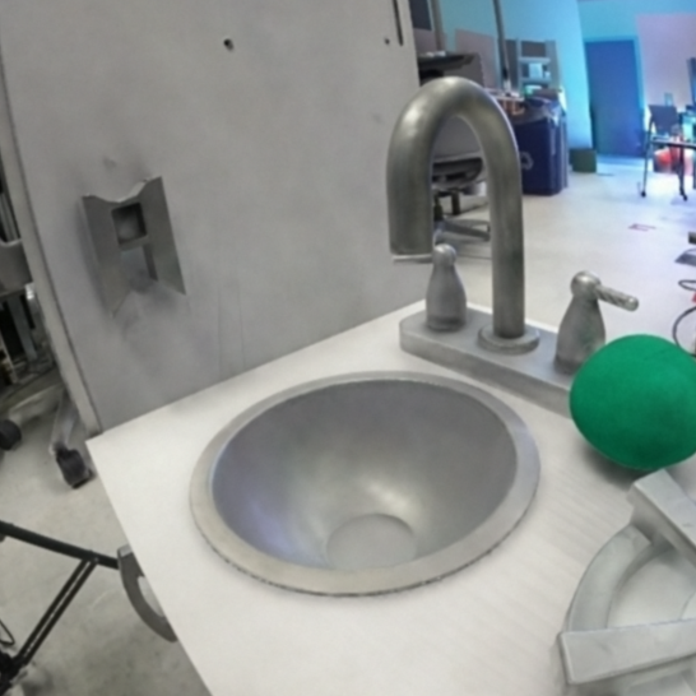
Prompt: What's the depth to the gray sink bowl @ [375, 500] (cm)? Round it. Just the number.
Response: 29

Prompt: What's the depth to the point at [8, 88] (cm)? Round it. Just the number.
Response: 19

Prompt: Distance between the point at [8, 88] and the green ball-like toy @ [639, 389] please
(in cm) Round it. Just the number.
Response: 32

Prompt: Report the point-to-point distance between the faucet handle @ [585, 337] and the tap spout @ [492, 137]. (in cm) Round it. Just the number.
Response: 11

